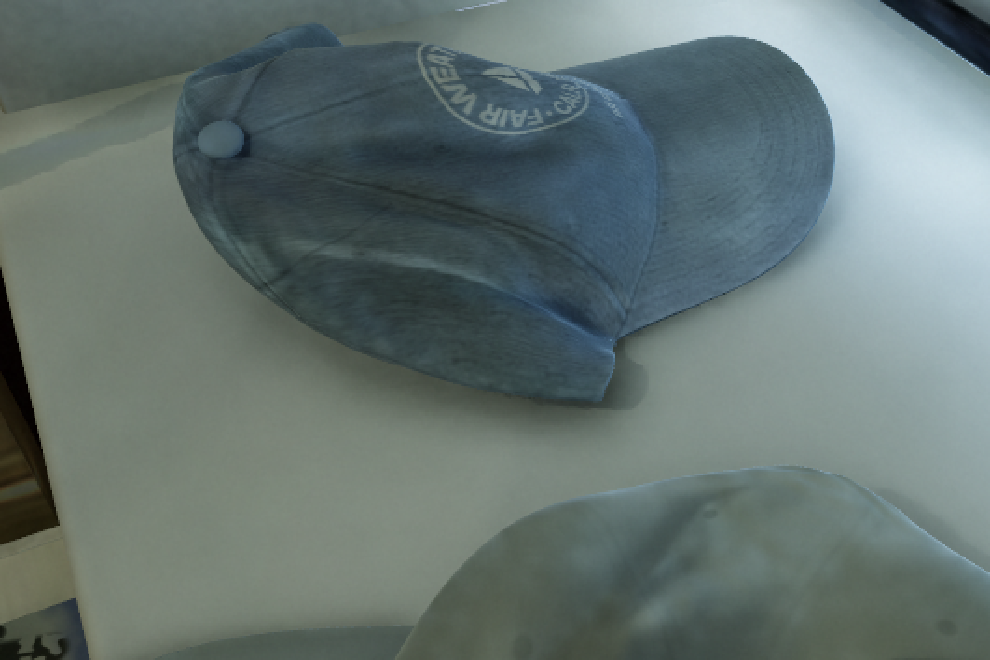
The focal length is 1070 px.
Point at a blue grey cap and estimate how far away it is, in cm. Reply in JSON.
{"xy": [330, 206], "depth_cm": 33.7}
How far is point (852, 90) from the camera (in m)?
0.490
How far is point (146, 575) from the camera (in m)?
0.307
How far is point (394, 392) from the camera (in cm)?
35.7
